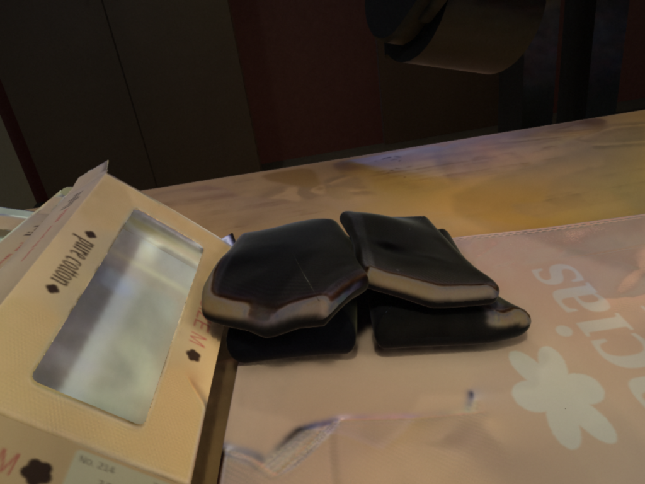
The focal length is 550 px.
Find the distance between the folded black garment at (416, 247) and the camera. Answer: 11.9in.
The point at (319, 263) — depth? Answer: 10.7in.
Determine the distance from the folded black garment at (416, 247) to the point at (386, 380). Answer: 2.9in.
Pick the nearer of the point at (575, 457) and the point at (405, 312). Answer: The point at (575, 457).
